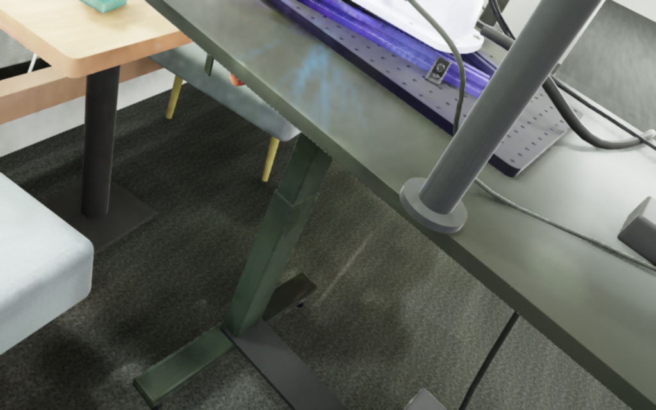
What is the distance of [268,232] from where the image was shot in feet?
3.21

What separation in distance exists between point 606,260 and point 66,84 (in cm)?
132.5

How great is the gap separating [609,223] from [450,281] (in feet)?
4.08

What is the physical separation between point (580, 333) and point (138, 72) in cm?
148.3

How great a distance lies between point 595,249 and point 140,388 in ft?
2.98

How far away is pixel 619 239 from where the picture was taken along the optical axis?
524 mm

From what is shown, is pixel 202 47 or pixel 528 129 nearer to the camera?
pixel 202 47

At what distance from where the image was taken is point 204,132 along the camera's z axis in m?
1.90

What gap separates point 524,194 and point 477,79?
0.18 metres

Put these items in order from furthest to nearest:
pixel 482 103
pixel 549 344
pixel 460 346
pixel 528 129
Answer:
pixel 549 344
pixel 460 346
pixel 528 129
pixel 482 103

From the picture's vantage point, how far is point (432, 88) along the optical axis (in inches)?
24.02

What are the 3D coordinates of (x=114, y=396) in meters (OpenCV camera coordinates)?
(-0.466, 0.420, 1.099)

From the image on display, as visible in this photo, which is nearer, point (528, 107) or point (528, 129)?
point (528, 129)

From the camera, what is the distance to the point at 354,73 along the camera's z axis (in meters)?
0.59

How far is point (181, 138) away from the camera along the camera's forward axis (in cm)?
182.9

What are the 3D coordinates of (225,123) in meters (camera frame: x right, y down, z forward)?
(-0.405, -0.321, 1.990)

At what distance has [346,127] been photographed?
0.49 m

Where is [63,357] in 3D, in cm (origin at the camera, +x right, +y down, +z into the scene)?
(-59.3, 34.0, 112.3)

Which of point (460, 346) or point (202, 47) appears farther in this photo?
point (460, 346)

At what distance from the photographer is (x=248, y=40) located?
1.824ft

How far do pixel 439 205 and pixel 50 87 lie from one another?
1.21 m

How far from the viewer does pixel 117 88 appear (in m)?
1.18

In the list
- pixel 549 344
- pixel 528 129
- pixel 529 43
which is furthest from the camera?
pixel 549 344
